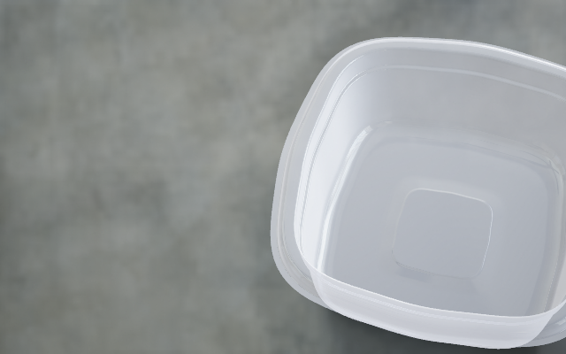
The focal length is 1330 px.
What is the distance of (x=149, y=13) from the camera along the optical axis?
2.724 feet

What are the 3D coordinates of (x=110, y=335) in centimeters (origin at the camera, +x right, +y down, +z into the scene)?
(-9.3, 8.6, 71.8)

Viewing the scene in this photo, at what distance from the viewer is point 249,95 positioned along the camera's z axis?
0.794 m

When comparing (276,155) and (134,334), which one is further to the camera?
(276,155)

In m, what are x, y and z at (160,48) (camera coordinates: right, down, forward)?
(-0.075, -0.079, 0.816)

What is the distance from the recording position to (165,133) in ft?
2.571

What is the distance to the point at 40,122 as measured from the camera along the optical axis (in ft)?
2.600

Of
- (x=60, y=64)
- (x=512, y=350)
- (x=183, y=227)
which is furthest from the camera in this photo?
(x=60, y=64)

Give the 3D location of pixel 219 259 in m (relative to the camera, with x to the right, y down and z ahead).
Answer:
(-0.035, 0.046, 0.738)

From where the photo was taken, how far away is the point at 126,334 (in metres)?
0.718

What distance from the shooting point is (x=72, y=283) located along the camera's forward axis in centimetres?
73.6

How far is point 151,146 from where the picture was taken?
30.69 inches

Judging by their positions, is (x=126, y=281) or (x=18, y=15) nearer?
(x=126, y=281)

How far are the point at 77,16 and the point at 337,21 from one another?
163 mm

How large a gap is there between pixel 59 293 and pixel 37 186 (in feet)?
0.235

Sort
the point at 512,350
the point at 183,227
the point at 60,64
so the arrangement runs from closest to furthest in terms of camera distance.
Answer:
the point at 512,350 → the point at 183,227 → the point at 60,64

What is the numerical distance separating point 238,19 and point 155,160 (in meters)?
0.112

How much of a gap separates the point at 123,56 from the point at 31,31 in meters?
0.063

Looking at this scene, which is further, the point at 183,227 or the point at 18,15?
the point at 18,15

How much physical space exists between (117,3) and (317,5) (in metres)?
0.126

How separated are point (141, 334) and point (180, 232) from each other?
65 millimetres

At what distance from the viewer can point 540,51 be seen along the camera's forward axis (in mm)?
799

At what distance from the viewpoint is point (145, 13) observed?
2.725 ft
